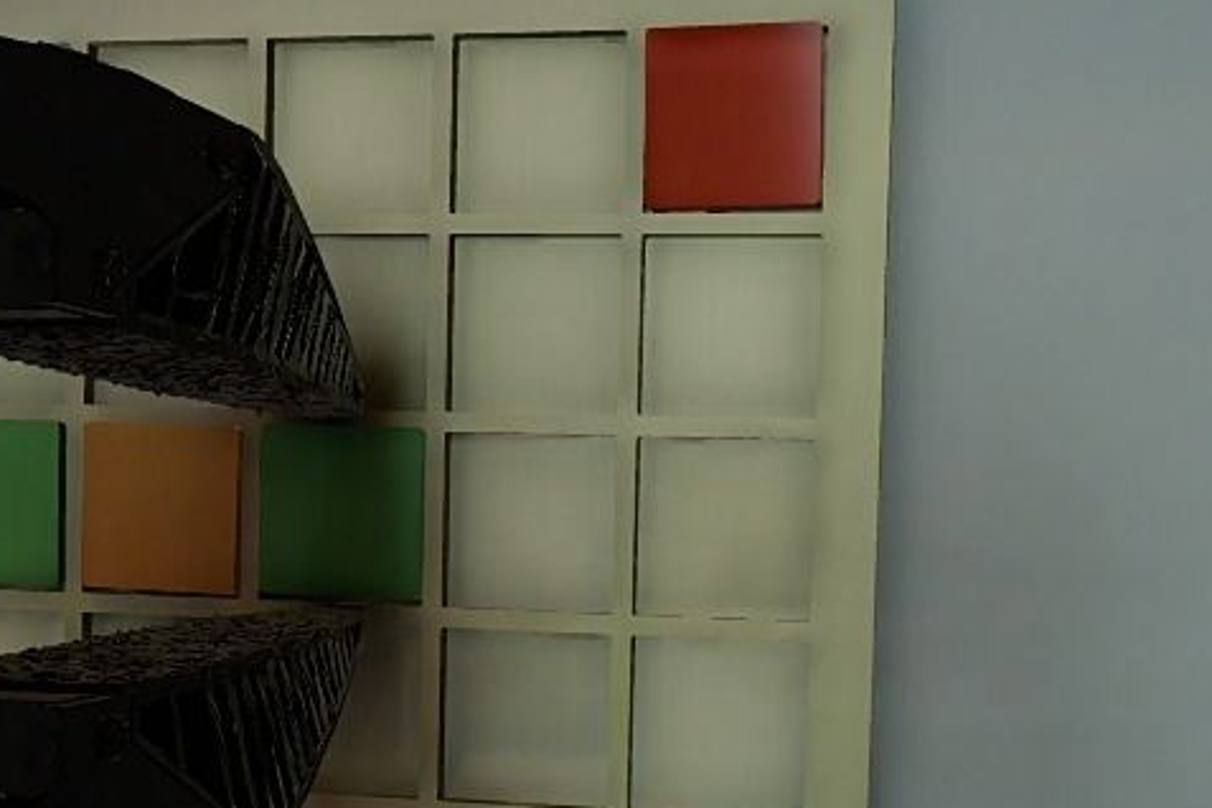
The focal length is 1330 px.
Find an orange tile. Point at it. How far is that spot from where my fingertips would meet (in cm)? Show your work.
Where the fingertips would meet: at (334, 513), depth ≈ 19.9 cm
Orange tile: at (135, 476), depth ≈ 20.3 cm
Ahead = object depth − fingertip depth = 20.3 − 19.9 = 0.4 cm
Right of the fingertips ≈ -3.1 cm
Down from the fingertips ≈ -0.6 cm
Total distance = √(ahead² + right² + down²) = √(0.4² + (-3.1)² + (-0.6)²) = 3.2 cm
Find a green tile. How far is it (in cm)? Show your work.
Pixel: (316, 496)
Edge pixels: (340, 593), (343, 426)
Apparent span = √((343 − 340)² + (593 − 426)²) = 167 px
True span ≈ 2.5 cm
Distance from the camera = focal length × true span / apparent span = 1330 × 2.5 / 167 = 19.9 cm
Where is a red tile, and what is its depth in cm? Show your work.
Pixel: (753, 153)
Edge pixels: (734, 26), (734, 210)
Apparent span = 210 − 26 = 184 px
True span ≈ 2.6 cm
Distance from the camera = focal length × true span / apparent span = 1330 × 2.6 / 184 = 18.8 cm
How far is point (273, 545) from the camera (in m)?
0.20
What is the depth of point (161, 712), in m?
0.14
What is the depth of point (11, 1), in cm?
20.4
